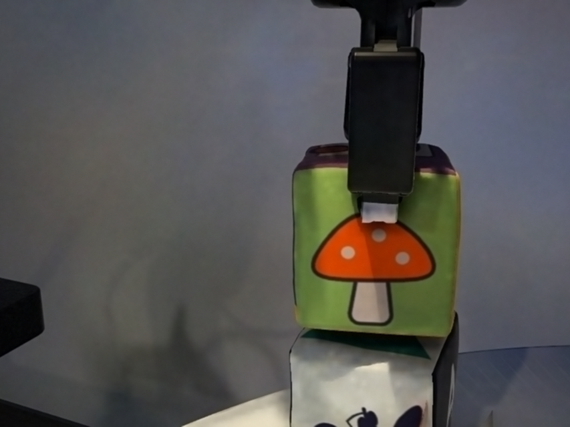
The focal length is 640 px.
Q: Distance of the point at (450, 335) from the lens, in centimeters? Just the number.
A: 34
Q: Please report the distance between the lens and the point at (494, 372). In centimeters, please. Just the number.
A: 45
Q: Estimate the camera's range to the point at (36, 358). In centimeters, please. Just the number.
A: 160
Q: Roughly how far is the point at (450, 335) from the point at (156, 352) in the actual scene, in centimeters? Just the number.
A: 117
Q: How far is the point at (36, 358) located from the point at (238, 344), in centimeters? Just the number.
A: 60
